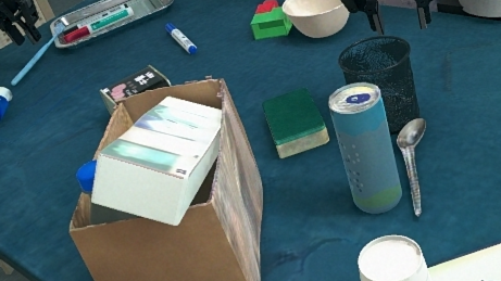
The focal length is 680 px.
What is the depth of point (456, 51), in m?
0.981
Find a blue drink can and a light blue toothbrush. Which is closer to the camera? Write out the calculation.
Blue drink can: at (377, 177), depth ≈ 71.5 cm
Light blue toothbrush: at (59, 26), depth ≈ 139.4 cm
Comparison: 71.5 < 139.4
Closer to the camera: blue drink can
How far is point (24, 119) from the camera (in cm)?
116.0
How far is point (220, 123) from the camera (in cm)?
72.3
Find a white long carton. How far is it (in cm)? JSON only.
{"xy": [140, 180], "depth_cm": 54.2}
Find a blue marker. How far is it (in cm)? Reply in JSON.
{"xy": [180, 37], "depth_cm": 123.5}
